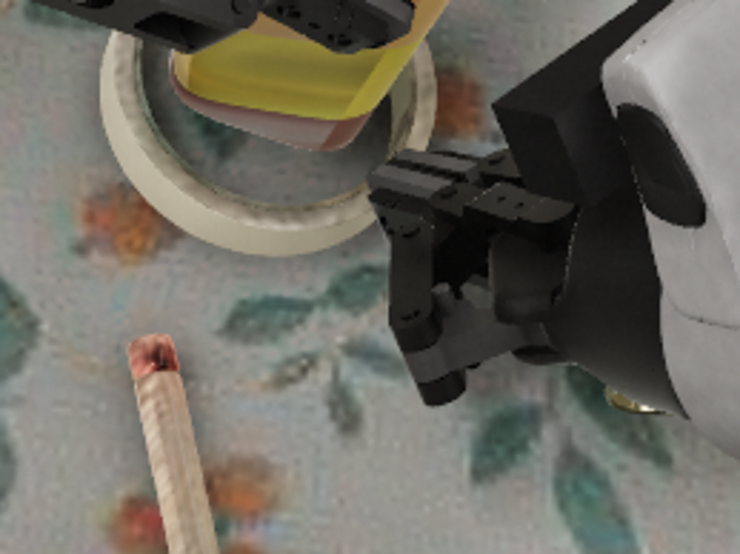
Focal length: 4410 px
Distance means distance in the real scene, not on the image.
The Euclidean distance from the spot at <150, 24> to the spot at <704, 209> measures 157mm.
The distance from the camera to the spot at <150, 24> comes out to 1090mm.
As far as I can tell, the spot at <655, 32> is 1020mm from the camera.
The depth of the spot at <278, 81> is 1172mm.
The spot at <615, 167> appears at a camera distance of 1037mm.
From the viewpoint of this photo, the spot at <390, 75> is 1162mm away.
